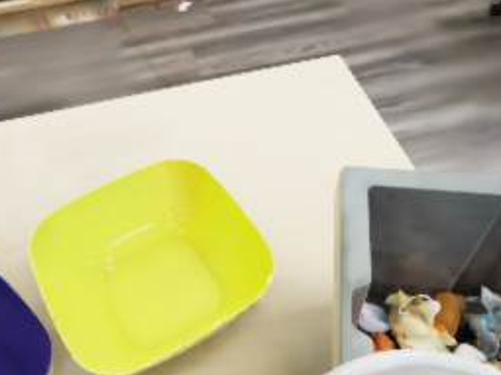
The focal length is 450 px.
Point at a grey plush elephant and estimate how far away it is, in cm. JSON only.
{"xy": [496, 311], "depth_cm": 36.9}
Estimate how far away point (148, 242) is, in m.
0.50
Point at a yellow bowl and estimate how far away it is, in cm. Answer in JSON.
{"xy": [97, 277], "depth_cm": 48.1}
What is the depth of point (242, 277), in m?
0.45
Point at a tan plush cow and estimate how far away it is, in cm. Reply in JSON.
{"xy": [405, 313], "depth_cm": 36.4}
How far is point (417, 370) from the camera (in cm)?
10.2
